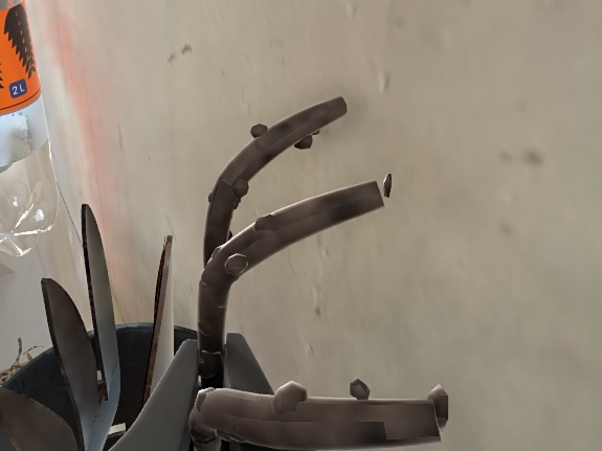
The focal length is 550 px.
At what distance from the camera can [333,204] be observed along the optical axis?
0.270ft

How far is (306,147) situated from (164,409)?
0.058 meters

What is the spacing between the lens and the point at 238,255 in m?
0.084

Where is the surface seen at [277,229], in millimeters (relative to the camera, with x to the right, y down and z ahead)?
(-4, 1, 84)

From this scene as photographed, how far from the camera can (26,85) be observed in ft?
1.276

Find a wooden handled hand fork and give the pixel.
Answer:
(331, 422)

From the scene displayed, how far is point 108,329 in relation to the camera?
0.577 feet

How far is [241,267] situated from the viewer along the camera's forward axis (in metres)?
0.084

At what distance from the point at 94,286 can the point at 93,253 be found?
0.010 m

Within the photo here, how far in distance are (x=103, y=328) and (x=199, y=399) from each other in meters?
0.109

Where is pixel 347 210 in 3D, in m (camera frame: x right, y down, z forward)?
(0.006, -0.002, 0.082)

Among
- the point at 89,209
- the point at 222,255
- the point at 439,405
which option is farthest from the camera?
the point at 89,209

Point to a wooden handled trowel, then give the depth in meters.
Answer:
(161, 360), 0.125 meters

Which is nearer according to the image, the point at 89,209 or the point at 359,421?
the point at 359,421

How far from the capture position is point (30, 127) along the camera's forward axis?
0.406 m

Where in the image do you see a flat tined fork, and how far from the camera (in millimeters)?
[41,448], 128 millimeters

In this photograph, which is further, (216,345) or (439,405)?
(216,345)

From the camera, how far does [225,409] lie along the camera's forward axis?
0.068 meters

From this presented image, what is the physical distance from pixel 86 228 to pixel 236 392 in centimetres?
9.1

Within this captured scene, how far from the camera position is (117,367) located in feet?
0.632
